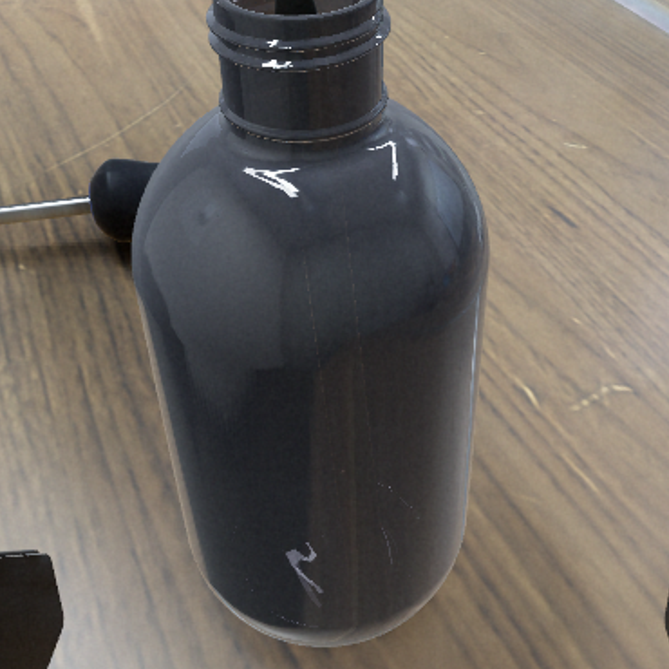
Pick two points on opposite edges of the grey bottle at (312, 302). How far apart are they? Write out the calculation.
Real size ≈ 5.7 cm
Edge pixels: (137, 302), (485, 302)
Size in the image = 485 - 137 = 348 px
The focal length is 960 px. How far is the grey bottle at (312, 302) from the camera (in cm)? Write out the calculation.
Distance = focal length × real size / size in the image = 960 × 5.7 / 348 = 15.7 cm
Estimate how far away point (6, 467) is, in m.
0.248
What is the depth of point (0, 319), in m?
0.292
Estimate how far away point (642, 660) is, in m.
0.207
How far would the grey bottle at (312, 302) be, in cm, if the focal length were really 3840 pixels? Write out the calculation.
Distance = focal length × real size / size in the image = 3840 × 5.7 / 348 = 62.9 cm
